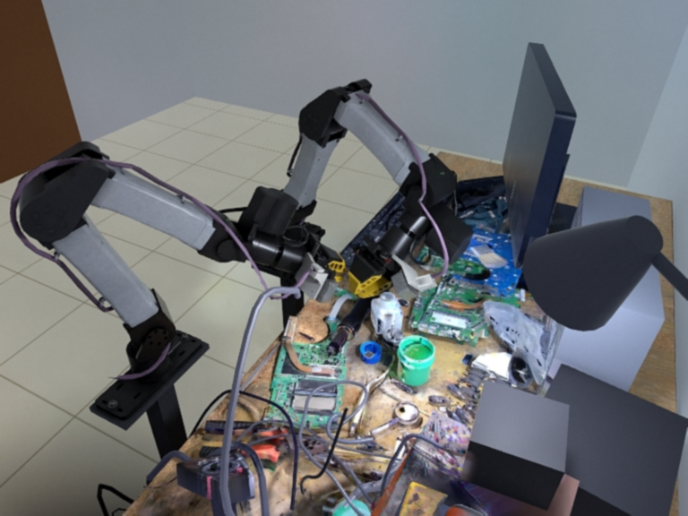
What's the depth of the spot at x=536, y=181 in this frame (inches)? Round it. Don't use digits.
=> thirty-eight inches
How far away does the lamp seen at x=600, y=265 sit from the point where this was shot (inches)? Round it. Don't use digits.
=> seventeen inches
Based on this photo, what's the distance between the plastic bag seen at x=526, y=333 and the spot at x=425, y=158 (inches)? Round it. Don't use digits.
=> fourteen inches
